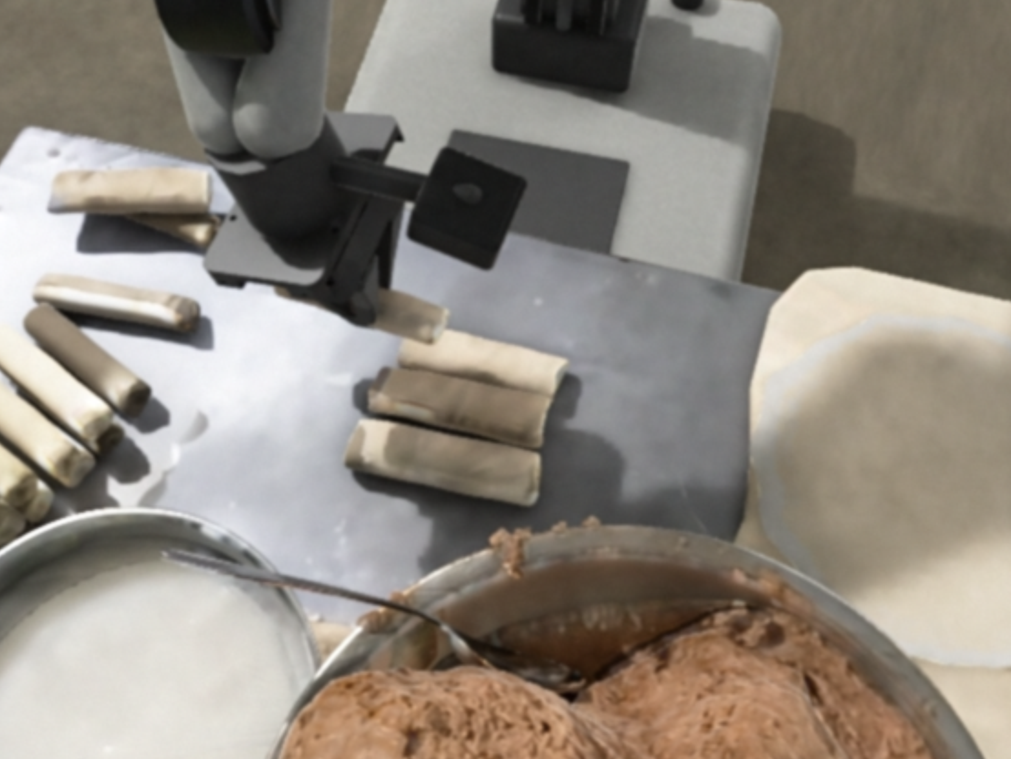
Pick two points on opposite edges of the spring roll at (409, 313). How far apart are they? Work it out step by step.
True size ~ 2.3 cm
Endpoints: (402, 337), (416, 295)
Size in pixels = sqrt((416 - 402)**2 + (337 - 295)**2) = 44 px
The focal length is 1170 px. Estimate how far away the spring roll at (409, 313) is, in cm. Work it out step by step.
Depth = focal length * true size / size in pixels = 1170 * 2.3 / 44 = 61.2 cm
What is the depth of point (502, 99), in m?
1.316
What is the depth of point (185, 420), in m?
0.669
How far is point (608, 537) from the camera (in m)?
0.506
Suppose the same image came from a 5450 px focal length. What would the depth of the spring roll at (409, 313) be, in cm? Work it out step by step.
Depth = focal length * true size / size in pixels = 5450 * 2.3 / 44 = 284.9 cm
